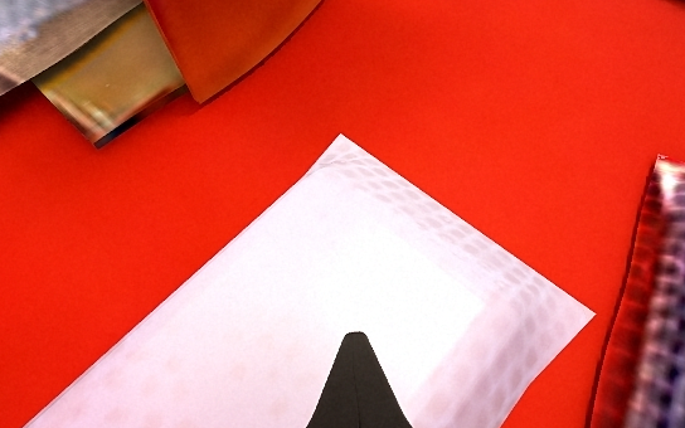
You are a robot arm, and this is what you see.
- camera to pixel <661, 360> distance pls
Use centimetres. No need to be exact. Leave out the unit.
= 17
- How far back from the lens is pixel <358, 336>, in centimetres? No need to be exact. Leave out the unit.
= 10
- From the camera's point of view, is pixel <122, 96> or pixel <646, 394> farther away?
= pixel <122, 96>
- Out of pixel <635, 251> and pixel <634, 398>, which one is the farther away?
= pixel <635, 251>
